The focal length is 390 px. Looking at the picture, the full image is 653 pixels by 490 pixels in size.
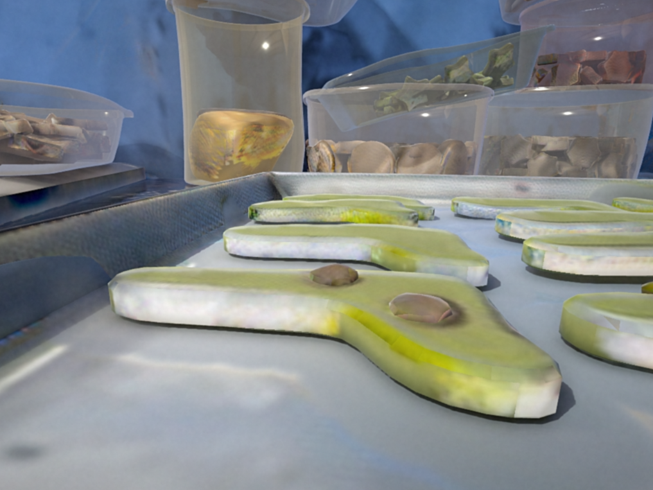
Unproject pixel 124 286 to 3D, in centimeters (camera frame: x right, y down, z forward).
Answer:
(-3.5, 0.7, 6.7)

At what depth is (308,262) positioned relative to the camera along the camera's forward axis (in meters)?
0.104

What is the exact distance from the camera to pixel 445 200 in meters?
0.205

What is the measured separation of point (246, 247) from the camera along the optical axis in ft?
0.342

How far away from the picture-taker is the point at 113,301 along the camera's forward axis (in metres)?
0.068

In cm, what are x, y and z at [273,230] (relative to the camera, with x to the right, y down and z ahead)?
(-1.5, -0.4, 11.1)

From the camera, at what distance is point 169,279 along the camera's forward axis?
7.0cm

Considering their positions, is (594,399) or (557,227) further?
(557,227)

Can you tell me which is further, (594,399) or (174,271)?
(174,271)

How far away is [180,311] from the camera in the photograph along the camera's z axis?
64mm

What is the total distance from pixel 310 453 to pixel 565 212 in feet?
0.426

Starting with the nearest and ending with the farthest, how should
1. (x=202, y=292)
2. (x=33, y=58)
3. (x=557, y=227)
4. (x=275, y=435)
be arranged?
(x=275, y=435)
(x=202, y=292)
(x=557, y=227)
(x=33, y=58)

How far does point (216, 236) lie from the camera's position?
13.2 cm

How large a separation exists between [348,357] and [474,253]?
0.148ft

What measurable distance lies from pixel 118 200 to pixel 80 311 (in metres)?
0.181

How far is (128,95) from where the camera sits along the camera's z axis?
0.356m

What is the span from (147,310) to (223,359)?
1.9 centimetres
